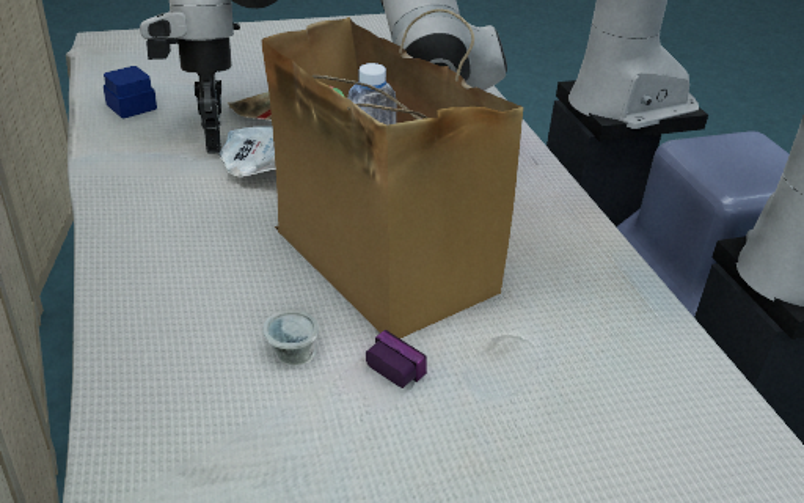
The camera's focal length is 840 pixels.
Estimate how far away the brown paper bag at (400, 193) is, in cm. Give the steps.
Actual size: about 35.0 cm
Opposite edges: (389, 40), (411, 332)
Size in pixels = sqrt((411 - 389)^2 + (332 - 40)^2) = 293 px
Depth = focal length * actual size / size in pixels = 840 * 35.0 / 293 = 100.3 cm
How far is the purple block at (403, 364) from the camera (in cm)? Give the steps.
Actual size: about 6.4 cm
Opposite edges: (374, 345), (422, 377)
Size in pixels = sqrt((422 - 374)^2 + (377 - 345)^2) = 58 px
Depth = focal length * actual size / size in pixels = 840 * 6.4 / 58 = 92.7 cm
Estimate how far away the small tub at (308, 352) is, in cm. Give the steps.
Actual size: about 4.4 cm
Opposite edges: (277, 356), (317, 350)
Size in pixels = sqrt((317 - 277)^2 + (356 - 350)^2) = 40 px
Depth = focal length * actual size / size in pixels = 840 * 4.4 / 40 = 92.4 cm
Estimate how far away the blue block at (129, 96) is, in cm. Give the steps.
Actual size: about 8.4 cm
Opposite edges: (123, 67), (134, 115)
Size in pixels = sqrt((134 - 123)^2 + (115 - 67)^2) = 49 px
Depth = focal length * actual size / size in pixels = 840 * 8.4 / 49 = 144.0 cm
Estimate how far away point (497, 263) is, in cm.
101.1
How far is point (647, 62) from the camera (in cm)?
136.7
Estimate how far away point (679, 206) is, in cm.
130.6
